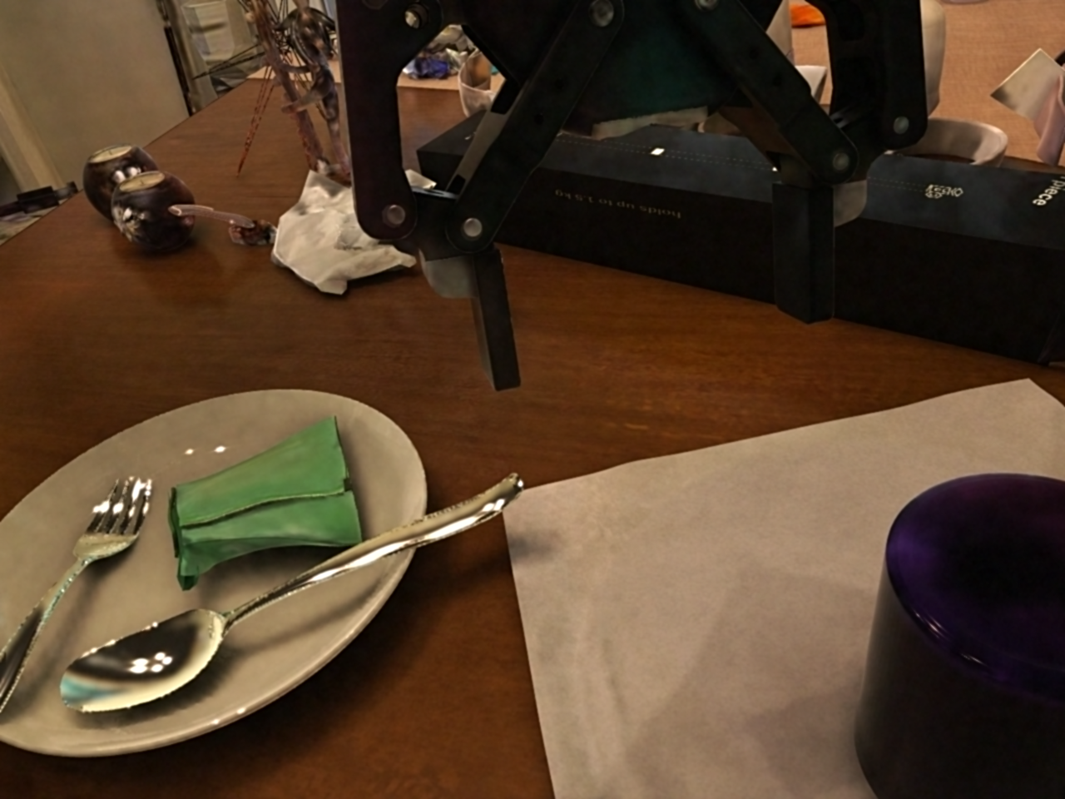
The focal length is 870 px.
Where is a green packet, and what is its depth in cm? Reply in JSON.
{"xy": [267, 503], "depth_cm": 40.8}
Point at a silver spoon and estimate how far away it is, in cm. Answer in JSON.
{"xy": [116, 668], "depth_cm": 36.9}
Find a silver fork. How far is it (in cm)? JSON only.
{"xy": [87, 543], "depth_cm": 43.4}
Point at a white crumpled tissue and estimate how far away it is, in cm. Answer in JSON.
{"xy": [312, 249], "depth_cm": 64.7}
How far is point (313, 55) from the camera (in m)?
0.67
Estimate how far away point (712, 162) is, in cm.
54.9
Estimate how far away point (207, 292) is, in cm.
65.8
